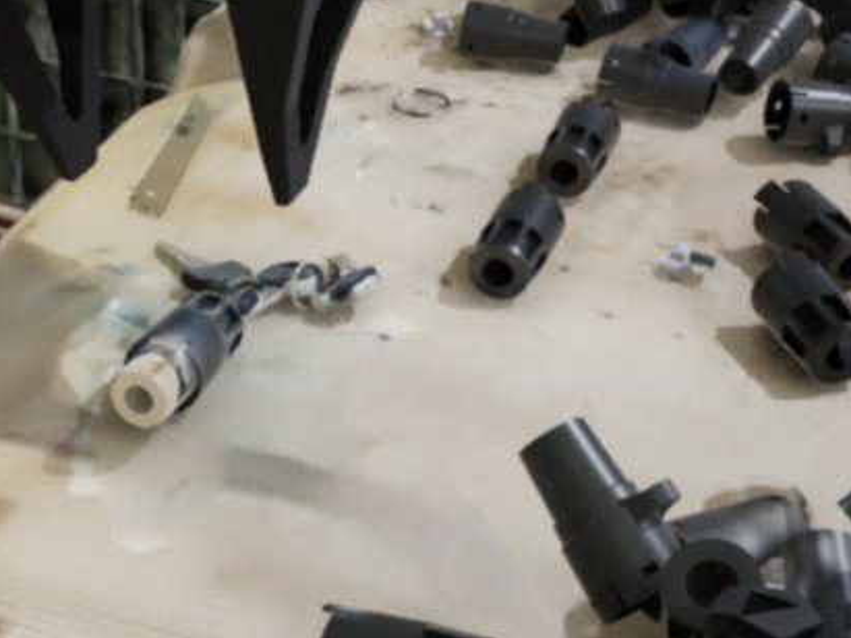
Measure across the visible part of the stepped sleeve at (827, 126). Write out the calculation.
True size: about 2.8 cm
Endpoints: (822, 157), (835, 85)
Apparent size = sqrt((835 - 822)^2 + (157 - 85)^2) = 73 px
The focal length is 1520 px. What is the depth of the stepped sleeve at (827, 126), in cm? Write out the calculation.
Distance = focal length * true size / apparent size = 1520 * 2.8 / 73 = 58.3 cm
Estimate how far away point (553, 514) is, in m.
0.36
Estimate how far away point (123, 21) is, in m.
1.45
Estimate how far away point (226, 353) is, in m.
0.45
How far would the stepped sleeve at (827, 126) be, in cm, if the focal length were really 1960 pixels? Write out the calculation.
Distance = focal length * true size / apparent size = 1960 * 2.8 / 73 = 75.2 cm
